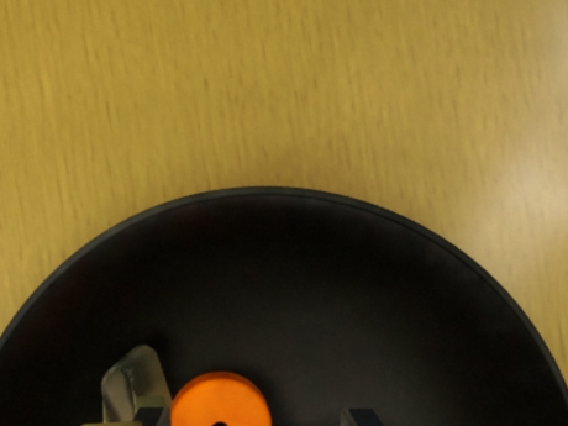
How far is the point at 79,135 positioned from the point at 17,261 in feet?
0.160

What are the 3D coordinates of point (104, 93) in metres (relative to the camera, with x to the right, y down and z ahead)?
(-0.062, -0.042, 0.279)

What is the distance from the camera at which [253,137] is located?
0.282 metres

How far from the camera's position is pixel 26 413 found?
0.243 m

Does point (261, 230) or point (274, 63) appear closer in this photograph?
point (261, 230)

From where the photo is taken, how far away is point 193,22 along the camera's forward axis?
11.04 inches

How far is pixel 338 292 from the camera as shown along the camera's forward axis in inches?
10.70

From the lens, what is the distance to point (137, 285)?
10.14 inches

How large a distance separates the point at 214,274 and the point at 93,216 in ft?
0.160

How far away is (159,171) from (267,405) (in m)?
0.089

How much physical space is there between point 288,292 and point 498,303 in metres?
0.075

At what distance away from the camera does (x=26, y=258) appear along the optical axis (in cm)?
27.9

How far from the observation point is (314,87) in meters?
0.283

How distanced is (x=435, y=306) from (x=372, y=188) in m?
0.049

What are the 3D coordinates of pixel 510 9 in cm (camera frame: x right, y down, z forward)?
(7.8, -7.0, 28.5)

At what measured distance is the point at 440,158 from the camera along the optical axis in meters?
0.285

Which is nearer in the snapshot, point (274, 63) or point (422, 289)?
point (422, 289)

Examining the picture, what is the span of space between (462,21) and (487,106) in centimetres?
3.1

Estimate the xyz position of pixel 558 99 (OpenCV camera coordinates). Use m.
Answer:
(0.095, -0.039, 0.287)

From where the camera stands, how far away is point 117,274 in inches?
9.70
